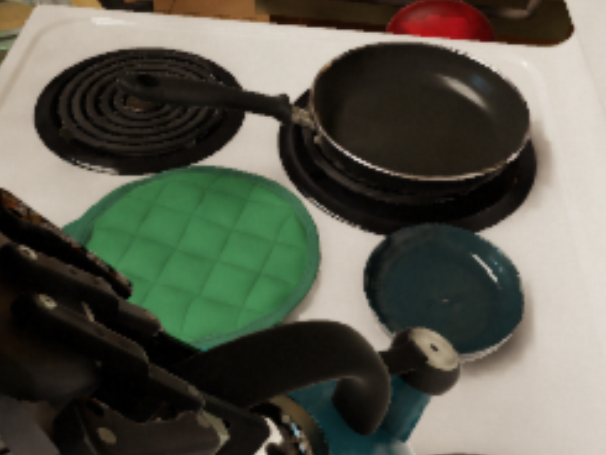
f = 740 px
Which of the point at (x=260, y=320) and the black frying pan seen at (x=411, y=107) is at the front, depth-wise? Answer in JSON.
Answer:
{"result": "point at (x=260, y=320)"}
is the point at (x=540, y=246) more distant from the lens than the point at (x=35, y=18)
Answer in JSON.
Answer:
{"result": false}
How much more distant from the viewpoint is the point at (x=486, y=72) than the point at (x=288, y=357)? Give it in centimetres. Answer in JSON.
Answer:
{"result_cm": 43.9}
